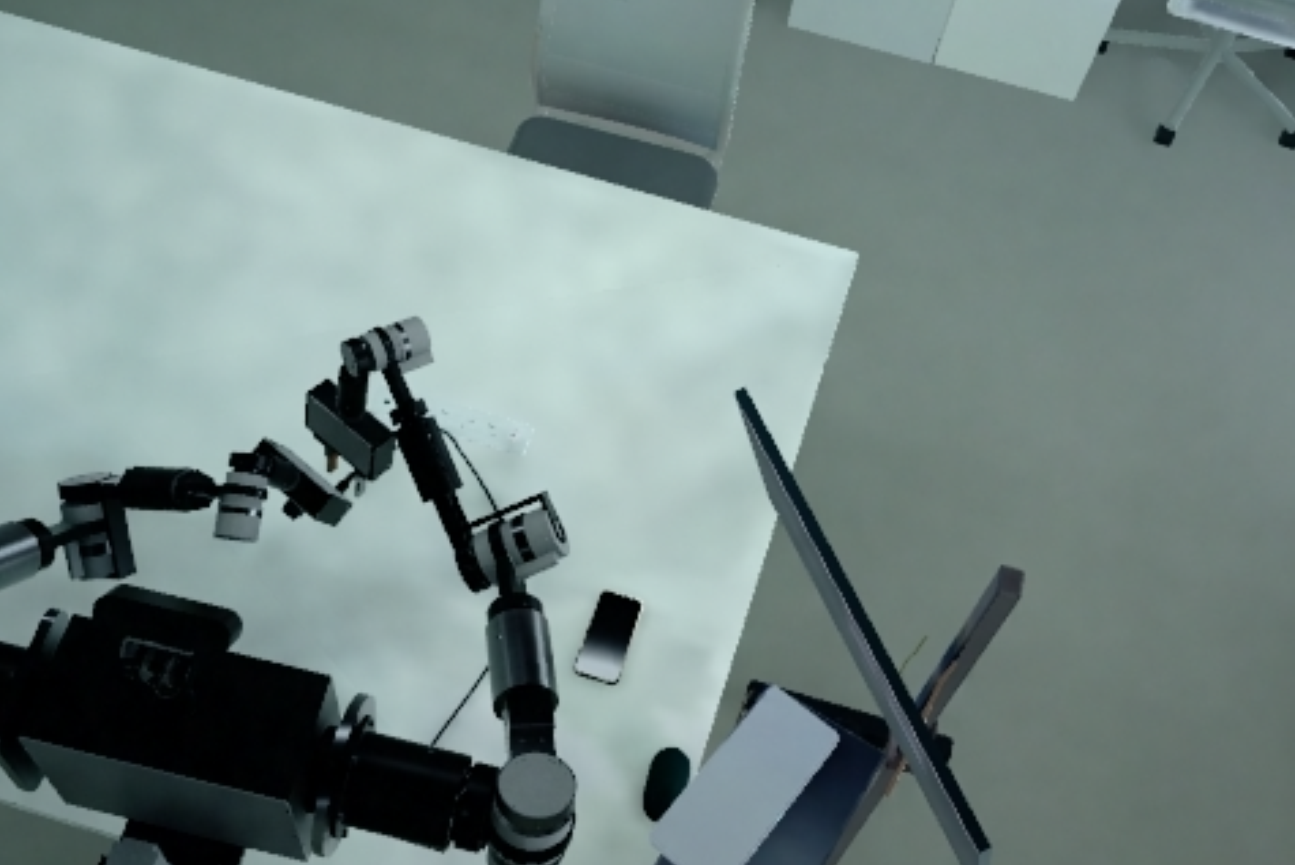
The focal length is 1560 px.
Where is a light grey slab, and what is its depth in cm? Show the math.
Location: (764, 768)
Edge pixels: (707, 761), (779, 817)
Apparent size = √((779 − 707)² + (817 − 761)²) = 91 px
Physical size ≈ 12.9 cm
Distance from the camera = focal length × physical size / apparent size = 1560 × 12.9 / 91 = 221.1 cm
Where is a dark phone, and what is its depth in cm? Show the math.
Location: (592, 656)
Edge pixels: (594, 678), (622, 595)
Apparent size = √((622 − 594)² + (678 − 595)²) = 88 px
Physical size ≈ 14.6 cm
Distance from the camera = focal length × physical size / apparent size = 1560 × 14.6 / 88 = 258.8 cm
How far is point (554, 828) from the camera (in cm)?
190.7
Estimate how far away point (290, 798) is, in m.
1.833
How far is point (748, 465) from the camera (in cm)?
268.8
